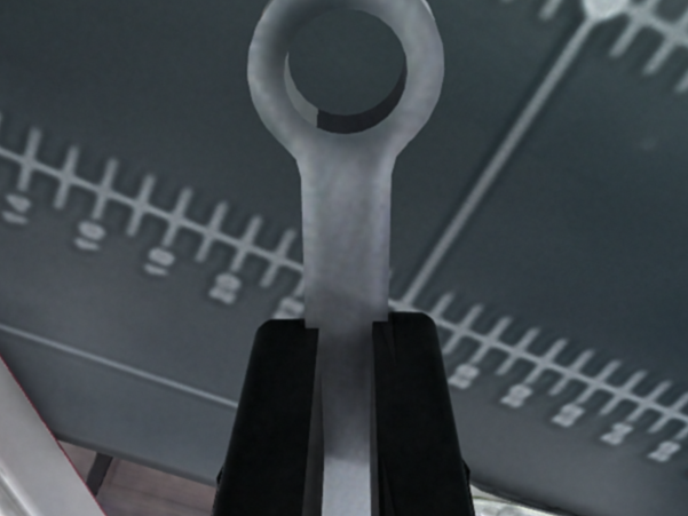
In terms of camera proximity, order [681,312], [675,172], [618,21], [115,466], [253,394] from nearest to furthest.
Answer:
[253,394], [618,21], [675,172], [681,312], [115,466]

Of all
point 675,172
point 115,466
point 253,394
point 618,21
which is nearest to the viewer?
point 253,394

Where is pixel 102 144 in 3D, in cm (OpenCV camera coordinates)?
(-6.2, -2.9, 17.9)

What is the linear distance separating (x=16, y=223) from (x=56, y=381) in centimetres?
6.0

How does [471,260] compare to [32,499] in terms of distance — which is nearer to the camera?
[471,260]

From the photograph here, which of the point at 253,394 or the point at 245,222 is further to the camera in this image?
the point at 245,222

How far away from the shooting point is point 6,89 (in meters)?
0.17

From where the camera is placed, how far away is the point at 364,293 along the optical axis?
0.221 feet

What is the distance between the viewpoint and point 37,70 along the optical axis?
0.17m

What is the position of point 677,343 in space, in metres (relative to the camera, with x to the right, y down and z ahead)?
(0.103, 0.027, 0.212)

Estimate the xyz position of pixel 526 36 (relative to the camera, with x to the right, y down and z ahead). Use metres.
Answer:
(0.043, -0.052, 0.161)

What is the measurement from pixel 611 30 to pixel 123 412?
0.19 metres

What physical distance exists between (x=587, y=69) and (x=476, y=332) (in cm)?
8.5

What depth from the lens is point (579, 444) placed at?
0.24 m

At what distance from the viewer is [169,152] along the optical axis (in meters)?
0.18

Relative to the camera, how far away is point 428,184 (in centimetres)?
18.3

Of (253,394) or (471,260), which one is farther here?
(471,260)

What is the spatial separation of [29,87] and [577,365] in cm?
17.6

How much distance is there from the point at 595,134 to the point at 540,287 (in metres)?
0.05

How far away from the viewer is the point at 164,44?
16.4cm

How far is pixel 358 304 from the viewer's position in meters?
0.07

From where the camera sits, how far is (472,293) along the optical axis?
7.99 inches
